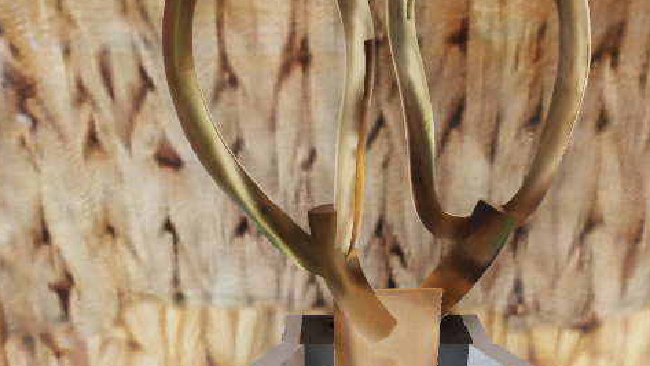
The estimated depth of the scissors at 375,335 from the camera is 134 millimeters.
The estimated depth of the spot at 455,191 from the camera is 159 millimeters.
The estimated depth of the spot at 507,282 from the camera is 169 millimeters.
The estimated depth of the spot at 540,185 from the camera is 127 millimeters.
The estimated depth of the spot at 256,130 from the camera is 152 millimeters.
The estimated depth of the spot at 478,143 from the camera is 154 millimeters.
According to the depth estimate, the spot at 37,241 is 164 millimeters from the camera.
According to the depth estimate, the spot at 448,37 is 144 millimeters from the camera.
